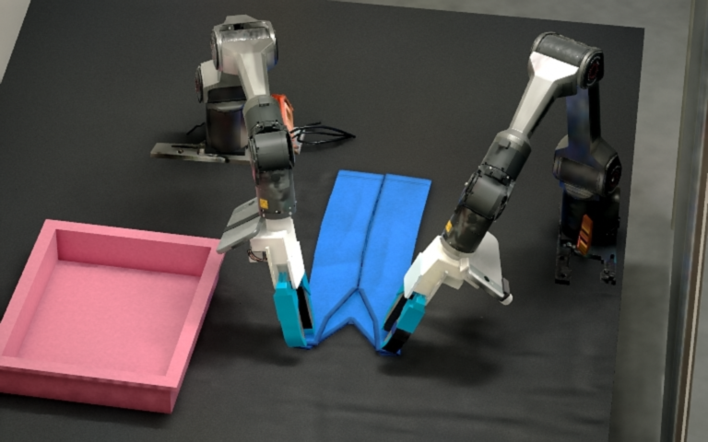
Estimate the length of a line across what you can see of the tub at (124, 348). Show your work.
True size ≈ 30.2 cm
Opposite edges: (9, 303), (201, 327)
Apparent size = √((201 - 9)² + (327 - 303)²) = 193 px
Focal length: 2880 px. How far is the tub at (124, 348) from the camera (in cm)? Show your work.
Distance from the camera = focal length · true size / apparent size = 2880 · 30.2 / 193 = 450.7 cm
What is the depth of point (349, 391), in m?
4.360
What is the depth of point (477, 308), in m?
4.518
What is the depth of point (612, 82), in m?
5.005
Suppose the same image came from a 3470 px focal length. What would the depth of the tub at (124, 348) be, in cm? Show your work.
Distance from the camera = focal length · true size / apparent size = 3470 · 30.2 / 193 = 543.0 cm
